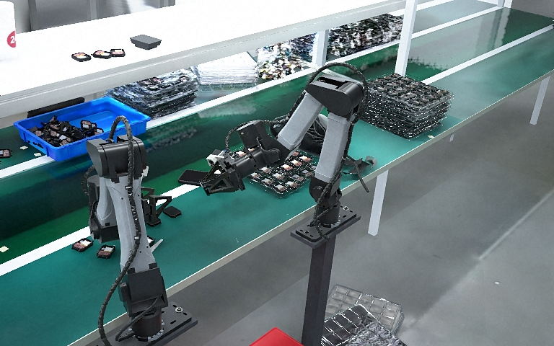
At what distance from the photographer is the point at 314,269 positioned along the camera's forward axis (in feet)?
5.95

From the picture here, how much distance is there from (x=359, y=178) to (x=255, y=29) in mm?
559

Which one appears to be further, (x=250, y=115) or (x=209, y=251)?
(x=250, y=115)

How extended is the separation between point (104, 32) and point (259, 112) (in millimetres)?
775

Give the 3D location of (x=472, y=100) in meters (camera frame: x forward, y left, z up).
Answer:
(2.692, -0.834, 0.309)

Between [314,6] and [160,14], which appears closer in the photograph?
[160,14]

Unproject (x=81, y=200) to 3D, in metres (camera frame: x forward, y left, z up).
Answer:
(1.798, 0.555, -0.079)

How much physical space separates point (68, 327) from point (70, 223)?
411mm

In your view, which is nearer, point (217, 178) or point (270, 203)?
point (217, 178)

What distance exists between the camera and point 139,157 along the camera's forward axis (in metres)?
1.25

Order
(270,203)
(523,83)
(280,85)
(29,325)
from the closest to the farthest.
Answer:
(29,325)
(270,203)
(280,85)
(523,83)

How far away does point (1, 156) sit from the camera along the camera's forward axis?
1968 millimetres

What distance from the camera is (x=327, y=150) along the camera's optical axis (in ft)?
5.32

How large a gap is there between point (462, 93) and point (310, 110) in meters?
1.38

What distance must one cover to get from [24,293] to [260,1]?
1.31 m

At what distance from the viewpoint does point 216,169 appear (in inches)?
68.31

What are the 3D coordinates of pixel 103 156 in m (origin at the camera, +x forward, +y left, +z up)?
(1.222, 0.335, 0.033)

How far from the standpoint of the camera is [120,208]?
1246 millimetres

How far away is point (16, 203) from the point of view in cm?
176.2

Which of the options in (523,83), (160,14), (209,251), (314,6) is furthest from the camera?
(523,83)

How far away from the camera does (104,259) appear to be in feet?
5.13

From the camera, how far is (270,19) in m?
2.05

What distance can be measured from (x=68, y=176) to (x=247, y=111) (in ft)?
2.55
